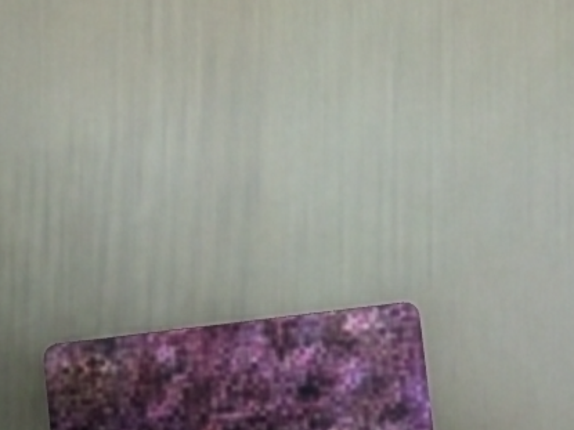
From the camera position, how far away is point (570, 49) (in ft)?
0.724

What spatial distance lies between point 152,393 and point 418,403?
0.193 ft

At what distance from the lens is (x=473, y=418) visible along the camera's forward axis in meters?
0.222

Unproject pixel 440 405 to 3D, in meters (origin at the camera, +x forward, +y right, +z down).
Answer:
(0.222, 0.034, 0.042)

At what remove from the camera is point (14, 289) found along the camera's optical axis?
21.2 cm

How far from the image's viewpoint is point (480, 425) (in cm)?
22.3

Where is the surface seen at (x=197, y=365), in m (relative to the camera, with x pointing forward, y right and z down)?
(0.215, -0.020, 0.033)

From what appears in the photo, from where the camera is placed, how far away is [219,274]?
216 millimetres

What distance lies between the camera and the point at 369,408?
219mm

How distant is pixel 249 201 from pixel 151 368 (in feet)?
0.142

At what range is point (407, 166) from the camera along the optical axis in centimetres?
21.9

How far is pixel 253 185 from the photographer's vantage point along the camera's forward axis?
0.216 meters

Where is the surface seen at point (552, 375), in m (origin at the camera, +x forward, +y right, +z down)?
(0.223, 0.058, 0.035)

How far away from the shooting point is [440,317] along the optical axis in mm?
221
